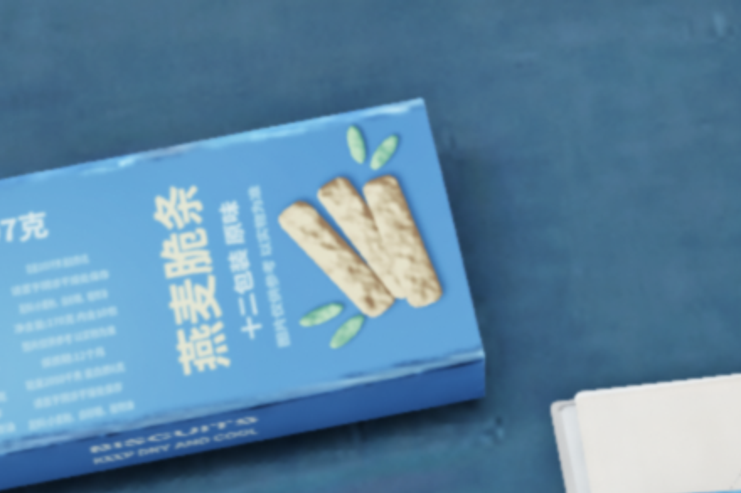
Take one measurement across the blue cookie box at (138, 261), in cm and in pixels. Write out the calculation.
True size ≈ 10.5 cm
Opposite edges: (118, 156), (176, 455)
Size in pixels = √((176 - 118)² + (455 - 156)²) = 305 px
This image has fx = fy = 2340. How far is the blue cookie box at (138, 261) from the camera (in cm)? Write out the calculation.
Depth = focal length × true size / size in pixels = 2340 × 10.5 / 305 = 80.6 cm
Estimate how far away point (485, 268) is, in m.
0.823
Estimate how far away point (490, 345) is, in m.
0.812
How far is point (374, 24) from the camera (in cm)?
86.0
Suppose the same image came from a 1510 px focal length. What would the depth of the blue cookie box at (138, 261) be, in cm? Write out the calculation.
Depth = focal length × true size / size in pixels = 1510 × 10.5 / 305 = 52.0 cm
